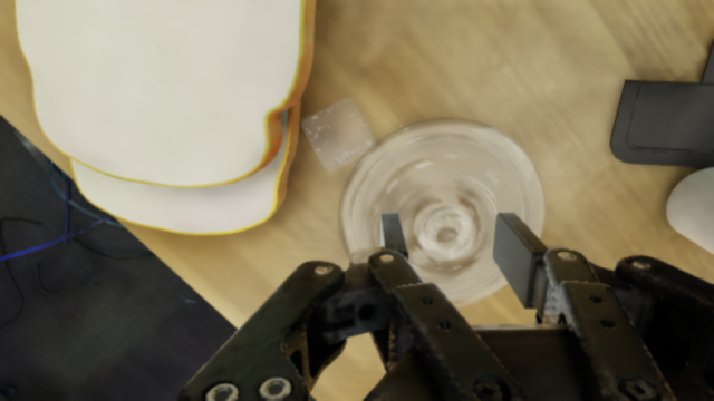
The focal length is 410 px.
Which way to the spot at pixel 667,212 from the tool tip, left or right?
right
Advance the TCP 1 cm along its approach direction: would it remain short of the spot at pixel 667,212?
yes
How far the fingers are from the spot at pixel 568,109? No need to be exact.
roughly 8 cm
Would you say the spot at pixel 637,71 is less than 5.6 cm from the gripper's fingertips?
no
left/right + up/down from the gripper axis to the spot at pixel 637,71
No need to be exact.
right: 8 cm and up: 6 cm
